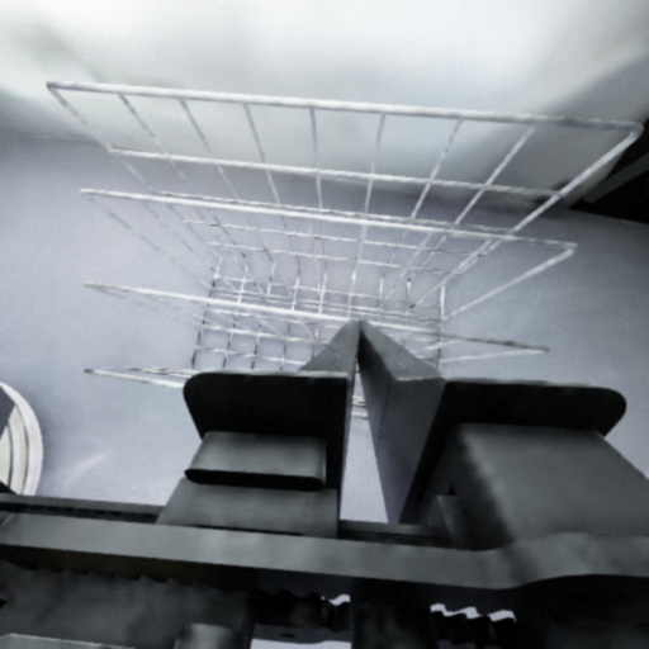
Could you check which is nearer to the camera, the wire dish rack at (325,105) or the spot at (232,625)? the spot at (232,625)
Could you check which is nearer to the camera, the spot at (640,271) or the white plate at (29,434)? the white plate at (29,434)
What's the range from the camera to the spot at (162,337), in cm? ~22.9 cm
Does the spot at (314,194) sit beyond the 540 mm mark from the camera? no
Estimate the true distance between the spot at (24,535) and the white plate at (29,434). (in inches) ~10.5 in
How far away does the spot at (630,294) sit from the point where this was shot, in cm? ~22.2 cm
